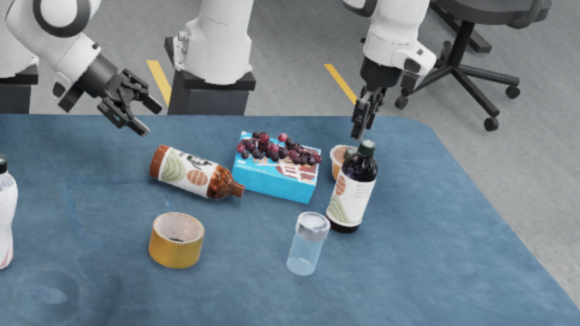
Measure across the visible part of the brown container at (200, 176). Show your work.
Actual size ≈ 18.5 cm
Endpoints: (152, 159), (243, 192)
Apparent size = √((243 - 152)² + (192 - 159)²) = 97 px
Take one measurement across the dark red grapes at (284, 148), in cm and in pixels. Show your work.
Actual size ≈ 15.2 cm
Endpoints: (239, 143), (312, 151)
Apparent size = √((312 - 239)² + (151 - 143)²) = 73 px
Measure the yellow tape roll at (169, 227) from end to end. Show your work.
Actual size ≈ 8.9 cm
Endpoints: (151, 235), (201, 245)
Apparent size = √((201 - 151)² + (245 - 235)²) = 51 px
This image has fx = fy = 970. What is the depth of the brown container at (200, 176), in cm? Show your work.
Depth = focal length · actual size / apparent size = 970 · 18.5 / 97 = 185.0 cm
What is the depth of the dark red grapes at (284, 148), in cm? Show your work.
Depth = focal length · actual size / apparent size = 970 · 15.2 / 73 = 202.0 cm
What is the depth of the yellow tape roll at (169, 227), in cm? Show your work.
Depth = focal length · actual size / apparent size = 970 · 8.9 / 51 = 169.3 cm
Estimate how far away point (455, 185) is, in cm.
204.0
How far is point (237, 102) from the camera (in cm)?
223.3
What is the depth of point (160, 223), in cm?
170.1
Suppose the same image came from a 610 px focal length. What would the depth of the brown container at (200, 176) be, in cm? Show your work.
Depth = focal length · actual size / apparent size = 610 · 18.5 / 97 = 116.3 cm
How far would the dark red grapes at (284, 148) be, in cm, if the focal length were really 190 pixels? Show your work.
Depth = focal length · actual size / apparent size = 190 · 15.2 / 73 = 39.6 cm
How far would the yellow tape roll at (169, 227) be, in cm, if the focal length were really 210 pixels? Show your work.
Depth = focal length · actual size / apparent size = 210 · 8.9 / 51 = 36.6 cm
